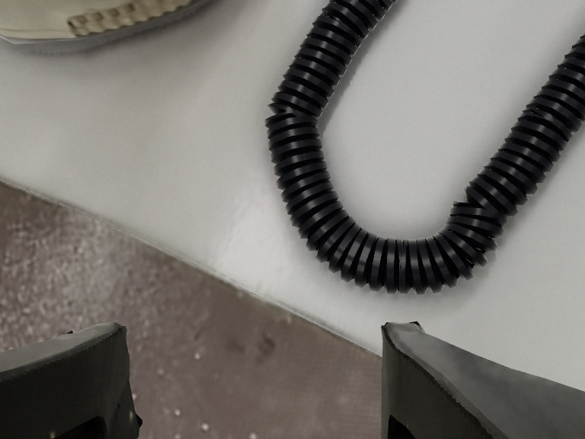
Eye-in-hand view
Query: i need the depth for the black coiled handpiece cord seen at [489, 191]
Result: 182 millimetres
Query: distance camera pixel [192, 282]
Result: 204 millimetres
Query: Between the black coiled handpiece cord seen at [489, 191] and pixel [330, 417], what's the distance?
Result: 77 millimetres
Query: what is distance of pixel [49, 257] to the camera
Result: 212 millimetres
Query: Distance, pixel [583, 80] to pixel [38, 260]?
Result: 166 millimetres
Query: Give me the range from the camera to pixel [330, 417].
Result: 194 millimetres
